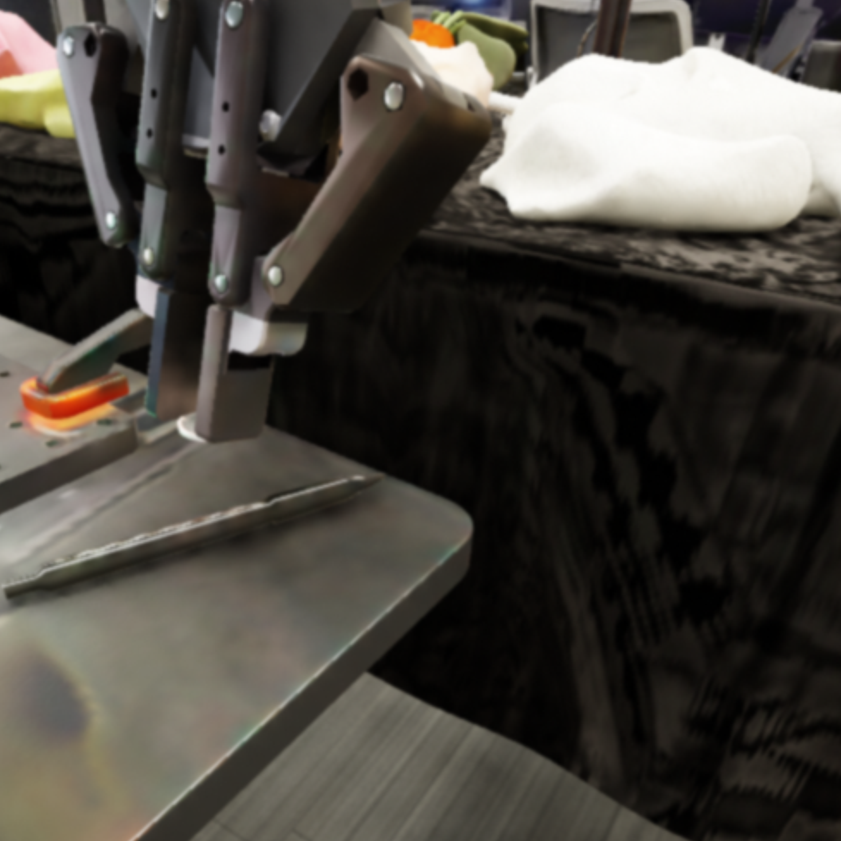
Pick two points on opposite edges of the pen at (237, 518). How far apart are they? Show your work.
Physical size: about 14.3 cm
Opposite edges: (3, 591), (384, 474)
Apparent size = sqrt((384 - 3)^2 + (591 - 474)^2) = 399 px
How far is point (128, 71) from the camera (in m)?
0.209
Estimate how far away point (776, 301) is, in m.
0.293
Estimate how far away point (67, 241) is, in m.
0.473
